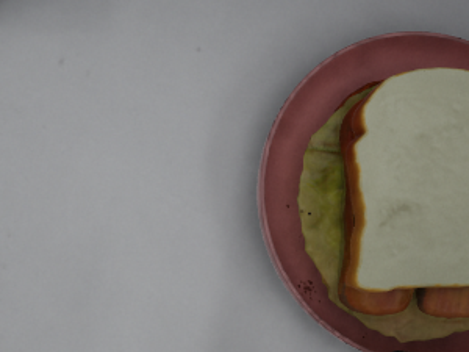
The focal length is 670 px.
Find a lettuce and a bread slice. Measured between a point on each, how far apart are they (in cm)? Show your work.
Lettuce: pixel (325, 221), depth ≈ 41.5 cm
Bread slice: pixel (430, 143), depth ≈ 39.7 cm
Difference across the image ≈ 7.4 cm
Depth difference = 41.5 - 39.7 = 1.8 cm
Distance = √(difference across the image² + depth difference²) = √(7.4² + 1.8²) = 7.6 cm
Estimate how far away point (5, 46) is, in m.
0.434
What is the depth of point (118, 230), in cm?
42.9
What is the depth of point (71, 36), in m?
0.439
